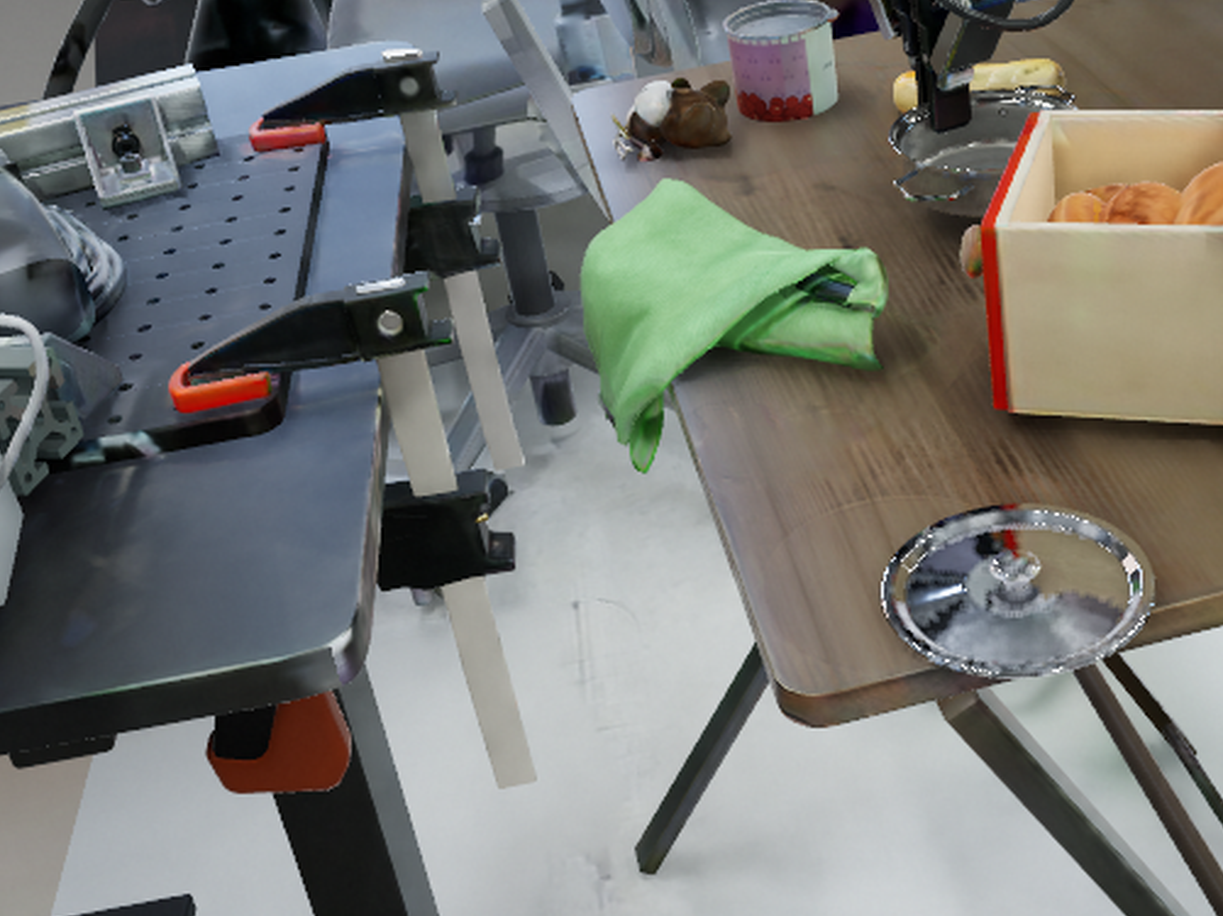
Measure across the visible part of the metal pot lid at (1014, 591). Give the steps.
Real size ≈ 9.7 cm
Edge pixels: (881, 591), (1156, 591)
Apparent size = 1156 - 881 = 275 px
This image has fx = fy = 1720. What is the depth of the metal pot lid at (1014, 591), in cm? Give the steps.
Distance from the camera = focal length × real size / apparent size = 1720 × 9.7 / 275 = 60.7 cm
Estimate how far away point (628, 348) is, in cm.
82.4
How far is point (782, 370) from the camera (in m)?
0.784
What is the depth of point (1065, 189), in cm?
77.4
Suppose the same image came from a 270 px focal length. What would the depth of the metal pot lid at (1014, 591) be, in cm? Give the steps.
Distance from the camera = focal length × real size / apparent size = 270 × 9.7 / 275 = 9.5 cm
